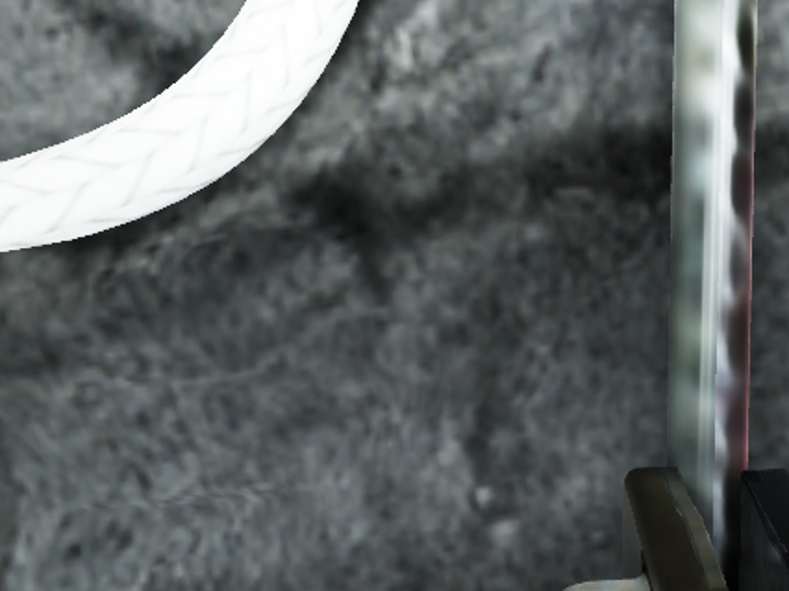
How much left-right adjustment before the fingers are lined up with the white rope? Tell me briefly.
Probably 5cm left.

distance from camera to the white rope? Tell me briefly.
It's about 17cm away.

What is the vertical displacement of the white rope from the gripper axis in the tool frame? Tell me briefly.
A correction of 6cm up.

